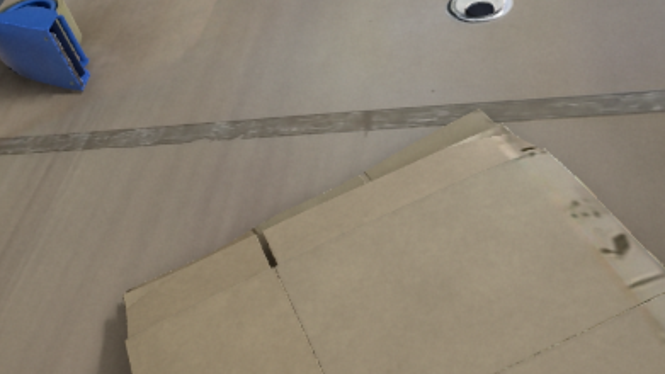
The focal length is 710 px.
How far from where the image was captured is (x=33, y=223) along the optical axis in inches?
23.47

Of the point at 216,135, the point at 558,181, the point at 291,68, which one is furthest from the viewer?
the point at 291,68

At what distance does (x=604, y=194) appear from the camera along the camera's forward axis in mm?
491

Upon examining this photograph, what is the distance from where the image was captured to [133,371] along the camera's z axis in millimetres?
433

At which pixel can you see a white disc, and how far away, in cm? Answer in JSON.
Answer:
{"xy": [460, 0], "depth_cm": 67.9}

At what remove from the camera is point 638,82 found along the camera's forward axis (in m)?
0.558

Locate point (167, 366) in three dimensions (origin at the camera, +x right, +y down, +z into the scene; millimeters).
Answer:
(-101, 110, 429)

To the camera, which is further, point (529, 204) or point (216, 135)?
point (216, 135)

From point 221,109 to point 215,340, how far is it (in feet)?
0.897

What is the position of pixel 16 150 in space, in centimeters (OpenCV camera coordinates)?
(-30.5, -3.5, 67.3)

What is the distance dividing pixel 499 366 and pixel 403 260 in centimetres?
9.0

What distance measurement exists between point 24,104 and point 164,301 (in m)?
0.365

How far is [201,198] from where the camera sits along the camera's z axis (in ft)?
1.882

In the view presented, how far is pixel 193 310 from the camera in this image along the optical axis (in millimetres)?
452

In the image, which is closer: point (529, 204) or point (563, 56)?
point (529, 204)

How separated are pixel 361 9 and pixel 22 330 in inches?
16.95

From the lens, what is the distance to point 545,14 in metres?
0.642

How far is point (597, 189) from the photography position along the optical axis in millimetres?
496

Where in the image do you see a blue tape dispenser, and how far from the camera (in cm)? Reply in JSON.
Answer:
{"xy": [48, 24], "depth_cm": 66.9}
